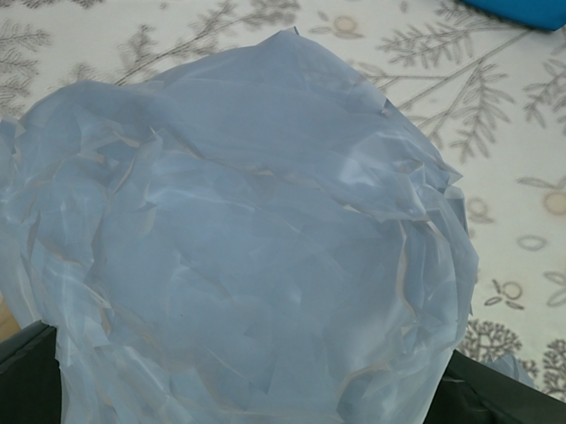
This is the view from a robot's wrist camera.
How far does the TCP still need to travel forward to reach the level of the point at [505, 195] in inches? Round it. 2 inches
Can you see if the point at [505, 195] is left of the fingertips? no
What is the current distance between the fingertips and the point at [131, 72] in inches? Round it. 4 inches
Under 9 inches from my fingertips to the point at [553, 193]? yes
